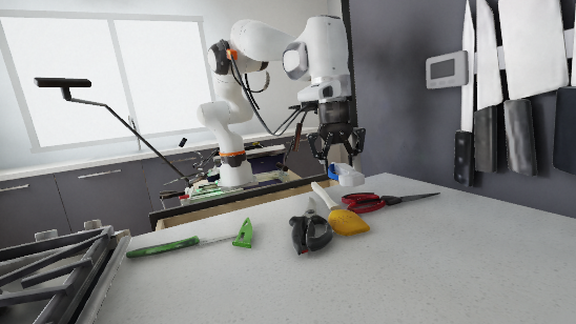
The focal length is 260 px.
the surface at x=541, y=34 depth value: 370 millimetres
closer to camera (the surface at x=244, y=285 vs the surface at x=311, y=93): the surface at x=244, y=285
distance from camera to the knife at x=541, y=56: 375 millimetres
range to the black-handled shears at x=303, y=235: 441 millimetres
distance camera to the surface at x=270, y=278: 352 millimetres
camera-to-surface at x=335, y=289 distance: 310 millimetres
